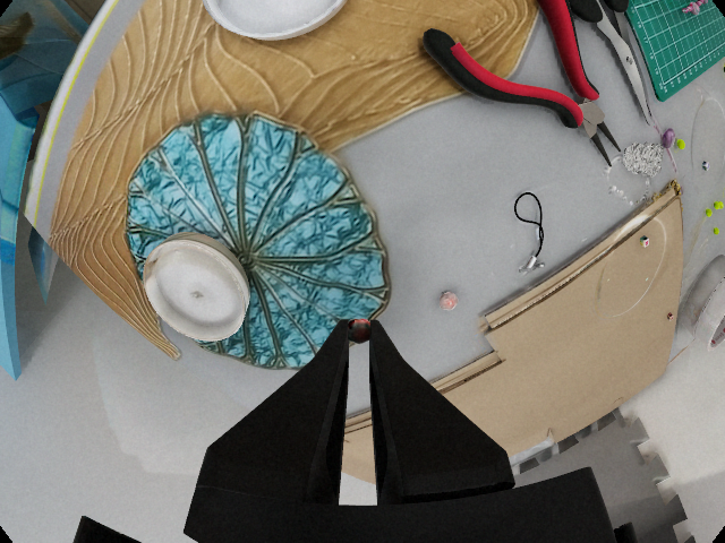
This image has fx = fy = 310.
Input: How far should you strafe to line up with the black handled scissors at (627, 54)? (Unit: centimeters)
Output: right by 14.2
Input: remaining TCP advance to the shallow oval container at (215, 296)? (Unit: centimeters) Leave out the unit.
Output: 4.9
Input: Does the end effector have to travel left to line up with the black phone strap cord at (526, 268)? Answer yes or no.
Output: no
Input: Estimate the left/right move needed to align the gripper with the flat brown cardboard sheets at (534, 385). (Unit: centimeters)
Output: right by 14.4
Input: how far is the flat brown cardboard sheets at (534, 385) in front of gripper along the direction its pointing
(Unit: centimeters) Leave out the unit.
Output: 4.5
Input: hand lined up w/ the flat cardboard at (495, 318) to within 5 centimetres? Answer yes or no.
Output: no
